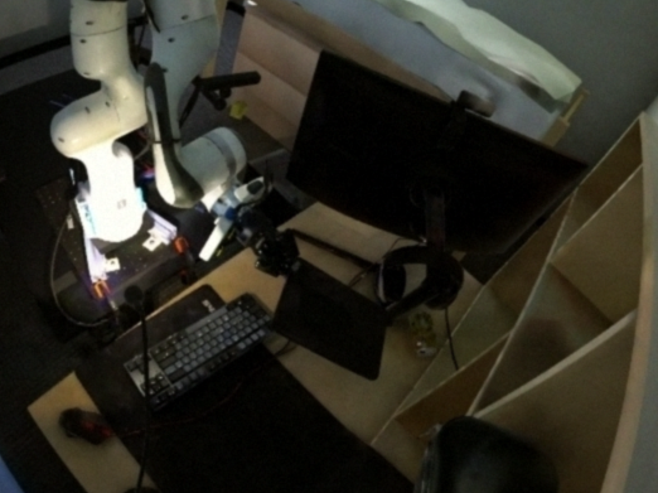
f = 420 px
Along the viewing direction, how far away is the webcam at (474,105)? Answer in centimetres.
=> The webcam at (474,105) sits about 83.0 cm away.
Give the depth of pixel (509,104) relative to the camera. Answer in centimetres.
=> Estimated at 163.5 cm.
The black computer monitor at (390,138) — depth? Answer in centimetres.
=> The camera is 88.1 cm from the black computer monitor at (390,138).
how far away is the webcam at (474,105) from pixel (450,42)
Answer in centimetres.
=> Around 109.2 cm, point to point.
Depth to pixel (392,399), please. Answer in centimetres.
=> 97.2 cm, roughly.
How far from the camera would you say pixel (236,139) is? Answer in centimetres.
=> 72.4 cm, roughly.
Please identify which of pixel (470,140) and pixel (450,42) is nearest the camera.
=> Pixel (470,140) is nearer the lens.
